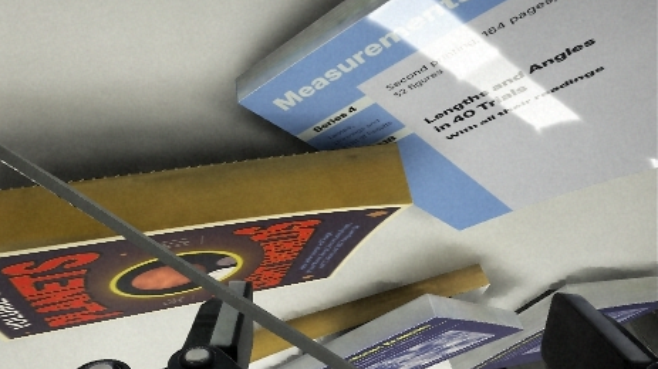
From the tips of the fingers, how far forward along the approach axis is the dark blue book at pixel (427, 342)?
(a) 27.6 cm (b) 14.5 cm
a
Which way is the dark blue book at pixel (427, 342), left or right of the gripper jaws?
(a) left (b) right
b
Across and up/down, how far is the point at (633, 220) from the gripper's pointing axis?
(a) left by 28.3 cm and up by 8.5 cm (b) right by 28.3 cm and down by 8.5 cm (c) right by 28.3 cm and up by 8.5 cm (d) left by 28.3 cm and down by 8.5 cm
b
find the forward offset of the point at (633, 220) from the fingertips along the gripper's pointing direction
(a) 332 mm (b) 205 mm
a
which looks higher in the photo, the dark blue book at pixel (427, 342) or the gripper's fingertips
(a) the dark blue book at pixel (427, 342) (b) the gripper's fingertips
b
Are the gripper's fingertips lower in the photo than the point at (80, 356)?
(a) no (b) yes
a
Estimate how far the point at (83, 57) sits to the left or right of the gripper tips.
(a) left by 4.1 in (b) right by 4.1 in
a
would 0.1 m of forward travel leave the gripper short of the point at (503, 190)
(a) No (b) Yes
b
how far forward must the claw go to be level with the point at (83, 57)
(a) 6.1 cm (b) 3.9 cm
b
